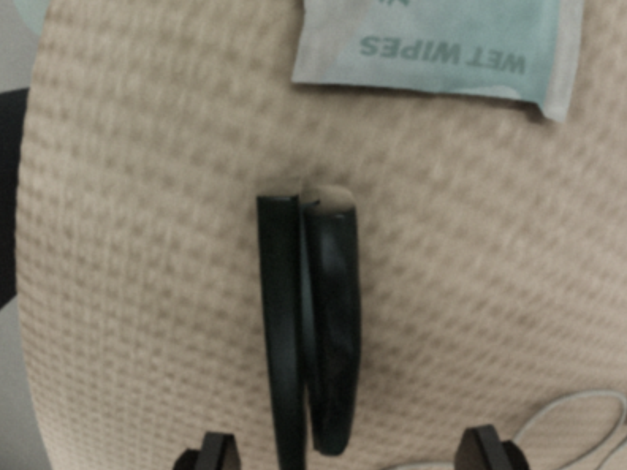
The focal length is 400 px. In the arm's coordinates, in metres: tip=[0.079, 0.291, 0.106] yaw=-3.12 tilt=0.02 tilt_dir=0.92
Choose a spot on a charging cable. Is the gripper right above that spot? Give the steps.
Charging cable: pixel (591, 393)
Spot straight below the gripper: (347, 393)
Gap right in the picture ≈ 0.136 m
Gap up in the picture ≈ -0.059 m
Picture right, in the arm's axes = (cos(yaw), sin(yaw)) = (cos(-3.12), sin(-3.12)) = (-1.000, -0.022)
Picture up, in the arm's axes = (-sin(yaw), cos(yaw)) = (0.022, -1.000)
Move = gap right × picture right + gap up × picture up = 0.136 × (-1.000, -0.022) + (-0.059) × (0.022, -1.000) = (-0.137, 0.056) m
New position = tip + move = (0.079, 0.291) + (-0.137, 0.056) = (-0.058, 0.347) m
Length of the move = √((-0.137)² + 0.056²) = 0.148 m
Lined up (within 0.02 m)? 0.148 ≥ 0.02, so no
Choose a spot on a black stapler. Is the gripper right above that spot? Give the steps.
Black stapler: pixel (307, 279)
Spot straight below the gripper: (347, 393)
Gap right in the picture ≈ -0.012 m
Gap up in the picture ≈ 0.037 m
Picture right, in the arm's axes = (cos(yaw), sin(yaw)) = (cos(-3.12), sin(-3.12)) = (-1.000, -0.022)
Picture up, in the arm's axes = (-sin(yaw), cos(yaw)) = (0.022, -1.000)
Move = gap right × picture right + gap up × picture up = -0.012 × (-1.000, -0.022) + 0.037 × (0.022, -1.000) = (0.013, -0.037) m
New position = tip + move = (0.079, 0.291) + (0.013, -0.037) = (0.092, 0.254) m
Length of the move = √(0.013² + (-0.037)²) = 0.039 m
Lined up (within 0.02 m)? 0.039 ≥ 0.02, so no
